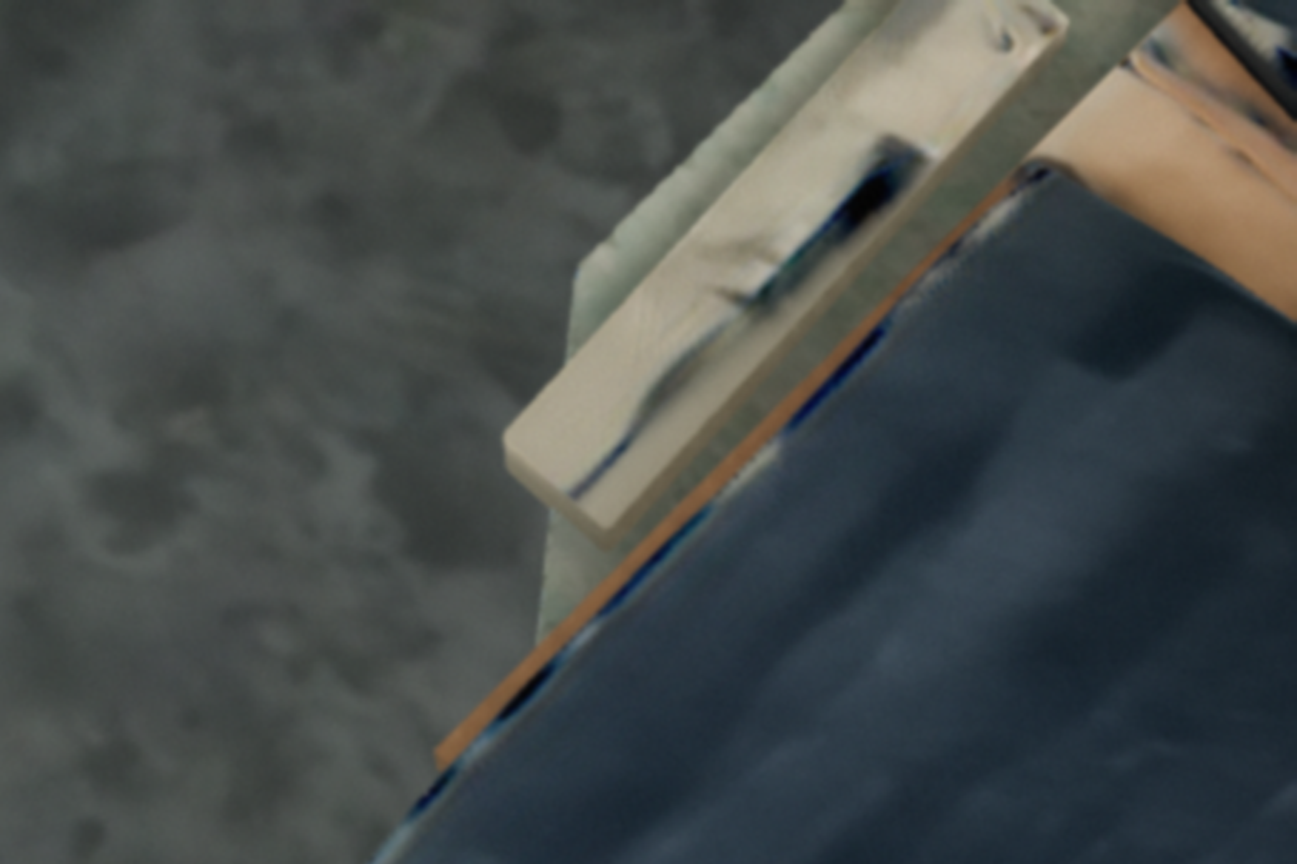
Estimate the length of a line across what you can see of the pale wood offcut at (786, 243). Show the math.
Real size ≈ 3.2 cm
Opposite edges: (726, 189), (841, 293)
Size in the image = √((841 - 726)² + (293 - 189)²) = 155 px
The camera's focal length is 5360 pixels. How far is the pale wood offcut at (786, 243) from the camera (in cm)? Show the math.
Depth = focal length × real size / size in the image = 5360 × 3.2 / 155 = 110.7 cm
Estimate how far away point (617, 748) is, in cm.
106.6
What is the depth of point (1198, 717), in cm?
104.8
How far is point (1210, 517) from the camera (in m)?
1.066
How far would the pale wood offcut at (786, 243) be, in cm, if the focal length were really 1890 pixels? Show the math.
Depth = focal length × real size / size in the image = 1890 × 3.2 / 155 = 39.0 cm
